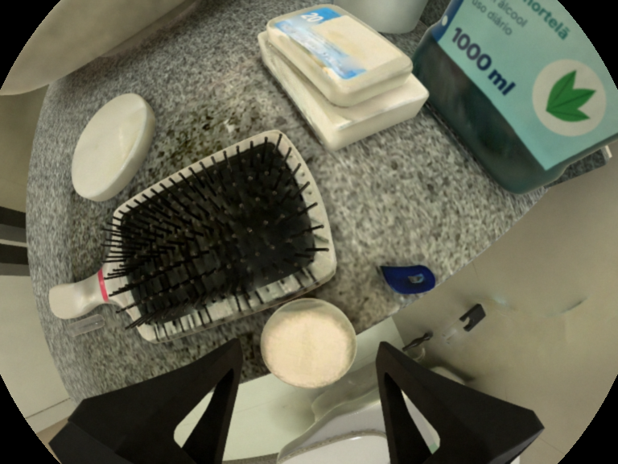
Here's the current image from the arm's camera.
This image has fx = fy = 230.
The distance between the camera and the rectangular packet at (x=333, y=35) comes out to 3.6 inches.
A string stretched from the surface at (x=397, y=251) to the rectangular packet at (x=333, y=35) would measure 4.8 inches.
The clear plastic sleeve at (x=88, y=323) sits 4.0 inches from the camera.
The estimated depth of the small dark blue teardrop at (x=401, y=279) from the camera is 4.3 inches.
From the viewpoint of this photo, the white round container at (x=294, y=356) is 3.8 inches away.
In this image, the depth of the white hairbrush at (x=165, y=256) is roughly 3.8 inches.
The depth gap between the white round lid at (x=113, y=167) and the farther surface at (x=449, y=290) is 11.1 inches.
